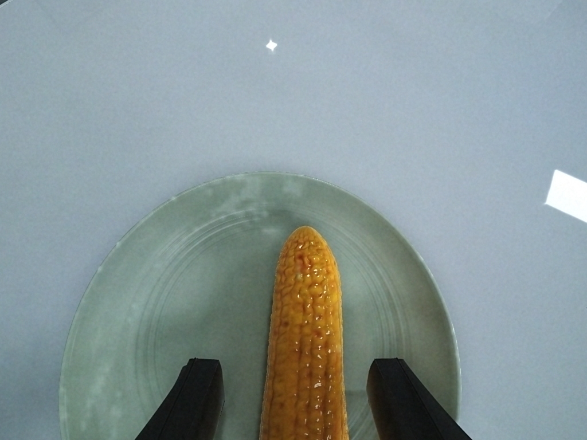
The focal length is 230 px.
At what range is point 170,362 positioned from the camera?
13.1 cm

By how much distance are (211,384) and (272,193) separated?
0.11 m

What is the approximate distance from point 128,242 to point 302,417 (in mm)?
125

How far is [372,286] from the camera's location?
14.6cm

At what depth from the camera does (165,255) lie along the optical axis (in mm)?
148

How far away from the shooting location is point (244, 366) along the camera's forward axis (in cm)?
13.1

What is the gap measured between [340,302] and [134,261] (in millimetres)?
121

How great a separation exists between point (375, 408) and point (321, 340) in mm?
30

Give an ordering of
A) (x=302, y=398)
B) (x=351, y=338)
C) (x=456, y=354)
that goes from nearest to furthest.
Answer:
(x=302, y=398) < (x=456, y=354) < (x=351, y=338)

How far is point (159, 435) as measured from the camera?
0.07 meters

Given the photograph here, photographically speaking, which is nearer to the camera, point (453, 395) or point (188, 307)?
point (453, 395)

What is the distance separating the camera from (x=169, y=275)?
0.15 meters

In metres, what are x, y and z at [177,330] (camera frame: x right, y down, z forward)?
(-0.069, 0.066, 0.137)

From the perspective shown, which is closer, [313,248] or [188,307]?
[313,248]

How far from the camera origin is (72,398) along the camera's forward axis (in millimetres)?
109

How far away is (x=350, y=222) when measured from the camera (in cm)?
15.1

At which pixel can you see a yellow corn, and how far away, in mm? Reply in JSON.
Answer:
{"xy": [316, 305], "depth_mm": 106}

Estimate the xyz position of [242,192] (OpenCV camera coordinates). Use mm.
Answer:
(-34, -18, 155)
